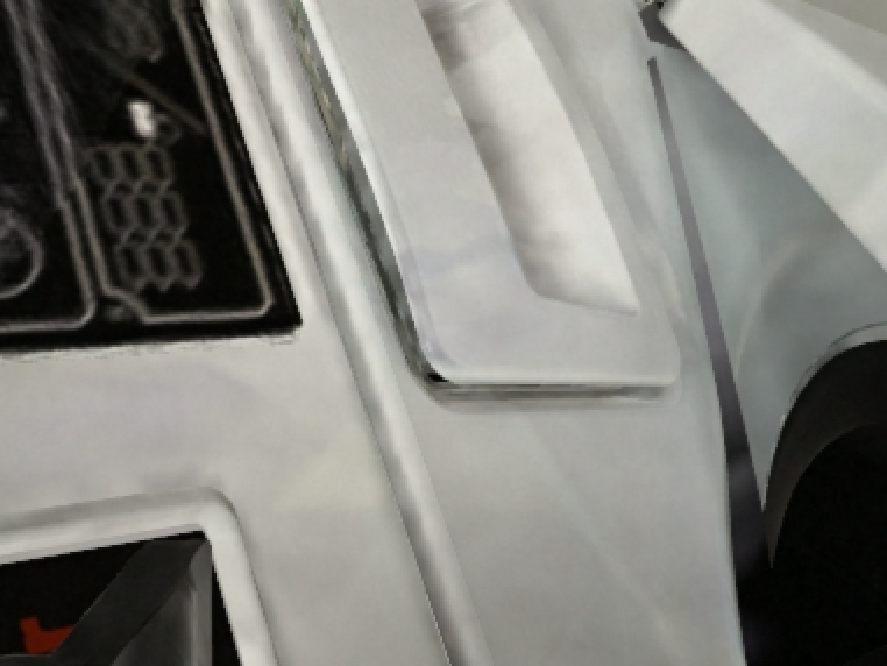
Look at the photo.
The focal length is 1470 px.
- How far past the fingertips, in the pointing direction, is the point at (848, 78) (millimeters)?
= 227
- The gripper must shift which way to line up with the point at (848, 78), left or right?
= right
